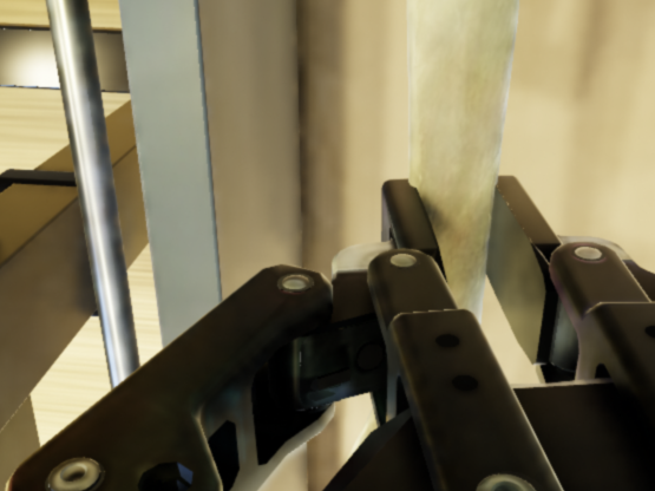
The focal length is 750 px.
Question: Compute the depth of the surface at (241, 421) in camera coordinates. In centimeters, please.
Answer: It's roughly 10.7 cm from the lens.

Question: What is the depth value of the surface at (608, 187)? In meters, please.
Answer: Around 0.353 m.

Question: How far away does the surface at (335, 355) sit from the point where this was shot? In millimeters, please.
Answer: 122 mm, roughly.

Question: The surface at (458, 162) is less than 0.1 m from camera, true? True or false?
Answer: false

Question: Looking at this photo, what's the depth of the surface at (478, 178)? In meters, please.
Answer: 0.157 m from the camera.

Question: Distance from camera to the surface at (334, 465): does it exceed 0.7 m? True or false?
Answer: false

